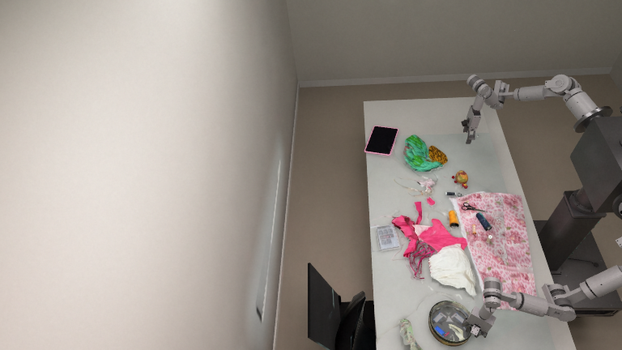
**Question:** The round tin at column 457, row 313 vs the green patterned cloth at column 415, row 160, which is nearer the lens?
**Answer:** round tin

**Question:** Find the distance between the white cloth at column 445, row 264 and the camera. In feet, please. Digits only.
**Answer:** 7.0

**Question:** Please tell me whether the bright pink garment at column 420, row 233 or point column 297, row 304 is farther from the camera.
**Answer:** point column 297, row 304

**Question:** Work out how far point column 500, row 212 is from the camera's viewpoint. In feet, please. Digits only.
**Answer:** 7.7

